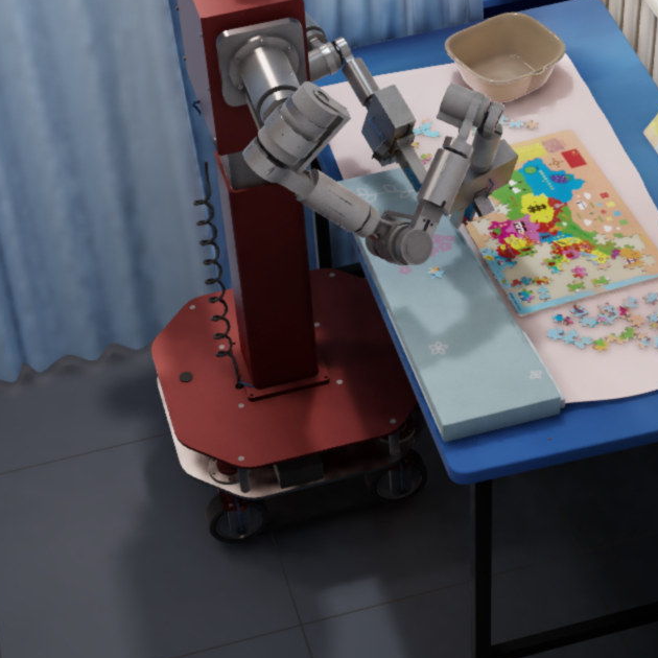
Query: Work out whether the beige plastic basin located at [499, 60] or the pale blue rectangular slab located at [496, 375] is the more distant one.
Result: the beige plastic basin
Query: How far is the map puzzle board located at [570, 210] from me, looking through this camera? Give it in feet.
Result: about 10.8 ft
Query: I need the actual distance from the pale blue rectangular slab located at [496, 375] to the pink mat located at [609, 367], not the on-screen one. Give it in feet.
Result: about 0.7 ft
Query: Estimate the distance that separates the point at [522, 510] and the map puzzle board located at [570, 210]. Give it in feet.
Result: about 2.5 ft
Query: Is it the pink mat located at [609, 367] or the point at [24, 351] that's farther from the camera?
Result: the point at [24, 351]
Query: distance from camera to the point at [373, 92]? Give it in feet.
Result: about 10.6 ft
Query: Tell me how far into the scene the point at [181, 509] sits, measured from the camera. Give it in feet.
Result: about 12.5 ft
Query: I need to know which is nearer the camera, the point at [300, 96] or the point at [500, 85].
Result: the point at [300, 96]
